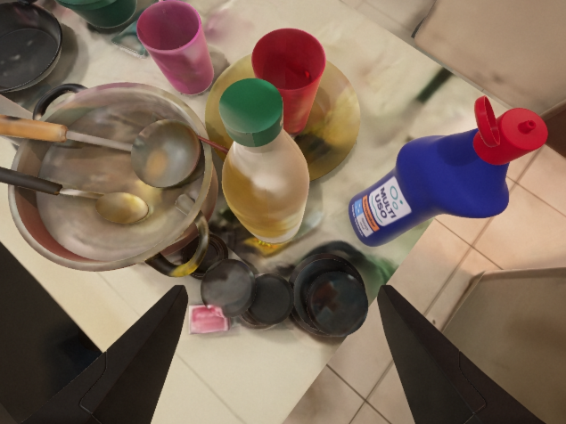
Operator: What depth does the camera see the yellow bottle at pixel x=258, y=190 at?
(A) 4.3 centimeters (B) 16.9 centimeters (C) 8.5 centimeters
Robot: B
Operator: the depth at the large dark disc at pixel x=332, y=290?
(A) 32.1 centimeters (B) 47.7 centimeters
Robot: A
Operator: What distance is there between the pink mug at pixel x=190, y=75 and the large dark disc at pixel x=332, y=290?
(A) 24.5 centimeters (B) 36.6 centimeters
Robot: B
Operator: What is the distance between the camera and the pink mug at pixel x=190, y=75?
(A) 54.4 centimeters (B) 80.3 centimeters (C) 25.0 centimeters (D) 36.9 centimeters
Robot: D
Operator: Determine whether the blue cleaner bottle at pixel x=426, y=165 or the small dark disc at pixel x=233, y=279 is closer to the camera.
(A) the blue cleaner bottle (B) the small dark disc
Robot: A
Operator: Which one is closer up, the spot at x=269, y=207 or the ladle at pixel x=176, y=150?
(A) the spot at x=269, y=207 (B) the ladle at pixel x=176, y=150
Robot: A
Operator: What's the range from the camera to the spoon at pixel x=110, y=202?
(A) 28.8 centimeters (B) 13.8 centimeters (C) 6.6 centimeters (D) 3.2 centimeters
Robot: A
Operator: camera distance: the spot at x=92, y=191 less than the spot at x=417, y=173?
(A) No (B) Yes
Robot: A
